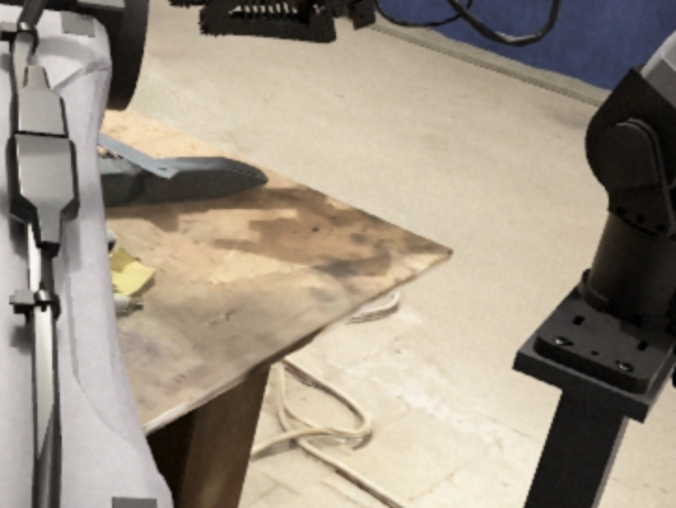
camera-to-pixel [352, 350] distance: 1.8 m
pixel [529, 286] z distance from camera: 2.1 m
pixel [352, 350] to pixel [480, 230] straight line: 0.6 m
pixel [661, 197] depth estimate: 0.8 m
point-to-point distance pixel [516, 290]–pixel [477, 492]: 0.6 m
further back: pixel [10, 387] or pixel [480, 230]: Pixel [480, 230]
